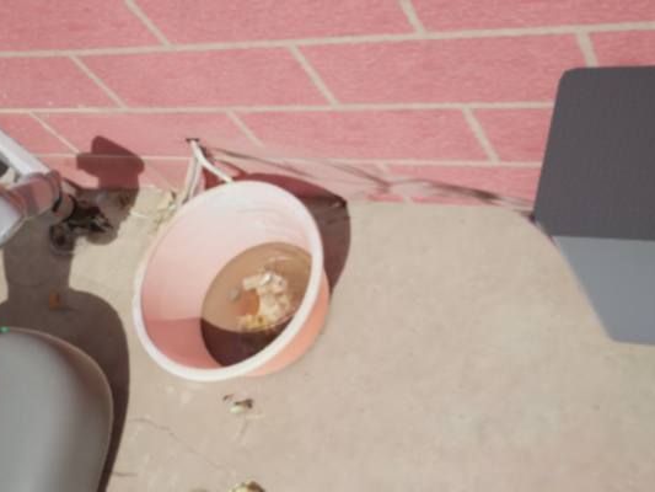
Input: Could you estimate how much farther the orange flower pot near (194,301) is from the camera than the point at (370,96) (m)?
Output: 0.50m
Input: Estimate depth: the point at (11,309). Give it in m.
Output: 2.76m
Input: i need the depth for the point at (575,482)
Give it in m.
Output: 1.95m
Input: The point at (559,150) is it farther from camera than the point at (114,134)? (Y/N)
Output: N
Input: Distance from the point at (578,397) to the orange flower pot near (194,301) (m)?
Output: 0.94m
